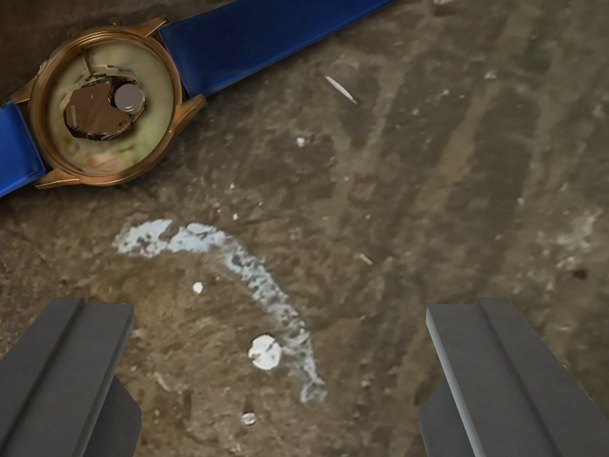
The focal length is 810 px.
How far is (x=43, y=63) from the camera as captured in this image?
195 millimetres

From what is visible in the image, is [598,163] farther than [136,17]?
No

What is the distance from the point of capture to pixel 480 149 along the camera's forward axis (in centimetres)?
18.1

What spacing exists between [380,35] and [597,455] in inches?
4.96

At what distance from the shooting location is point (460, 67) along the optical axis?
185 mm

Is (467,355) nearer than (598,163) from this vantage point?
Yes

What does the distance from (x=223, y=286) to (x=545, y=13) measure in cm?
9.5

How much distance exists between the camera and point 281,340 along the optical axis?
0.181 metres

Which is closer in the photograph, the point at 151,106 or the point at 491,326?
the point at 491,326

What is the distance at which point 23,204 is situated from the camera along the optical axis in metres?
0.198

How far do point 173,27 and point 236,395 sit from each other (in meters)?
0.087

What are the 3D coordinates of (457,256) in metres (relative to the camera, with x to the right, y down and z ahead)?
(0.034, 0.006, 0.178)

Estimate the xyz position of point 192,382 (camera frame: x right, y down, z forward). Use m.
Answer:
(-0.026, 0.035, 0.184)

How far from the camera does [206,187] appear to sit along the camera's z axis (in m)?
0.191

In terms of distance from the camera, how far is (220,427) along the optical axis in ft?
0.593

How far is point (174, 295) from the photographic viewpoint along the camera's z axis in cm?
18.8
